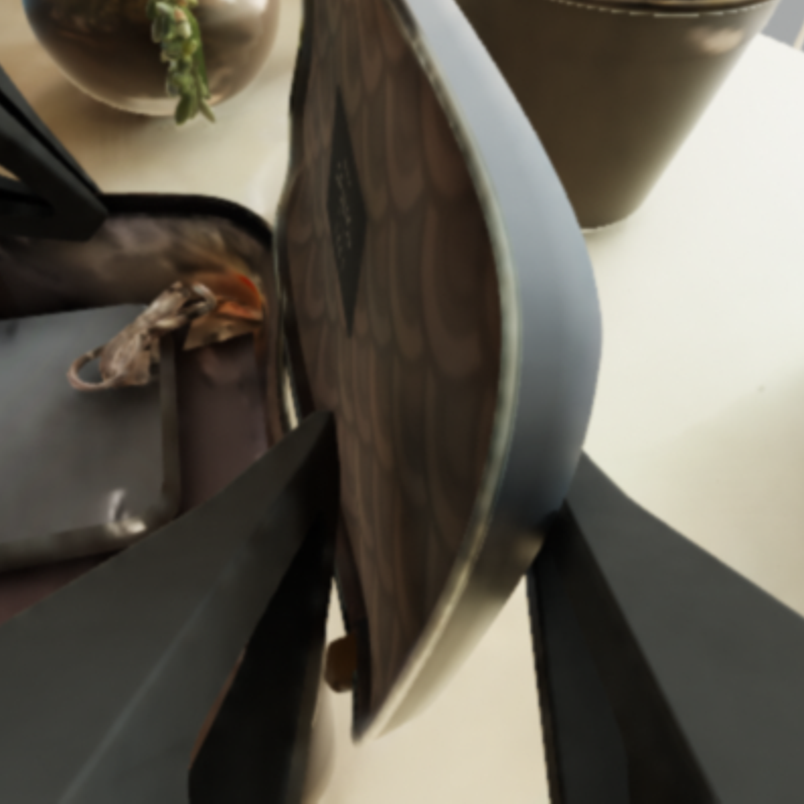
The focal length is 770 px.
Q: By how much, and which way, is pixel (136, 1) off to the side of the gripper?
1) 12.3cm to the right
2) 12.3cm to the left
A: 2
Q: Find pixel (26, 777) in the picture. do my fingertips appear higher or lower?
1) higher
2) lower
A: 1
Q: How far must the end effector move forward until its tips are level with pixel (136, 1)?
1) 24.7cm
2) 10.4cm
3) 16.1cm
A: 1
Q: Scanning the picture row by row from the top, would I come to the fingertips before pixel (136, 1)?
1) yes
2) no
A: 2
